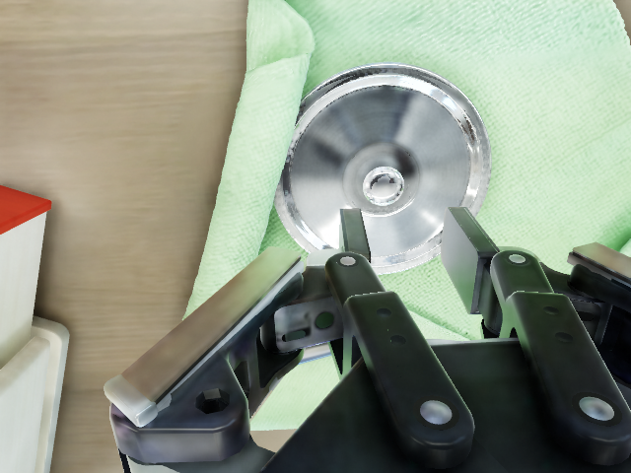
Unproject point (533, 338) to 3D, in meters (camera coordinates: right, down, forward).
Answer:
(0.042, 0.020, 0.090)

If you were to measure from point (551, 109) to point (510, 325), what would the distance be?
0.14m

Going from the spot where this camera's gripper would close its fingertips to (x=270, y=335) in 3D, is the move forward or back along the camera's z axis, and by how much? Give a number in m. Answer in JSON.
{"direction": "back", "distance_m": 0.049}

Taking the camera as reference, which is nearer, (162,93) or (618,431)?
(618,431)

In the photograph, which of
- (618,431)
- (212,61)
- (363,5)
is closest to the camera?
(618,431)

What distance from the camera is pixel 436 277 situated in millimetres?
235

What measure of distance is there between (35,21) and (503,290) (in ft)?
0.69

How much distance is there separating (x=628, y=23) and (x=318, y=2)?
125 millimetres

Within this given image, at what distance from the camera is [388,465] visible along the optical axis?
0.07 meters

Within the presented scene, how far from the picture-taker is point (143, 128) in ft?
0.70

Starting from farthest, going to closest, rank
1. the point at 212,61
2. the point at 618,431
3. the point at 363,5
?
the point at 212,61 → the point at 363,5 → the point at 618,431

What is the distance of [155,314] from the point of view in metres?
0.25

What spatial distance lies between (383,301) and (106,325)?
0.20 metres

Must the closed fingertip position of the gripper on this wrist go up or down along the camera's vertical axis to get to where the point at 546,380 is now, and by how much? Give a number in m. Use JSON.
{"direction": "down", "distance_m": 0.027}

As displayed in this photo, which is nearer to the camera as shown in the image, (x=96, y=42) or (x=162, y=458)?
(x=162, y=458)

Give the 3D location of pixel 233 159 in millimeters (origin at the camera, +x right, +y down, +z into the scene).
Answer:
(-34, -32, 195)

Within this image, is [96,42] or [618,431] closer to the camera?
[618,431]

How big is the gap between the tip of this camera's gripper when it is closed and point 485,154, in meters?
0.06

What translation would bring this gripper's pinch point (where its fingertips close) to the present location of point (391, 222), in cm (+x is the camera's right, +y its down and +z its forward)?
(0.4, -0.5, 4.6)

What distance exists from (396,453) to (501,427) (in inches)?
0.74

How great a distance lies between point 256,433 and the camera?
28.1 centimetres

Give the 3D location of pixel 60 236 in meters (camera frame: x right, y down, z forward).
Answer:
(-0.128, 0.000, 0.236)

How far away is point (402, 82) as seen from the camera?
0.19 m

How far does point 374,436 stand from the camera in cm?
7.8

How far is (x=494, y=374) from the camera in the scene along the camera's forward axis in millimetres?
90

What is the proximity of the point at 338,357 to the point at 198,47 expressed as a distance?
14.6cm

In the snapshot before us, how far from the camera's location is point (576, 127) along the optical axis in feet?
0.67
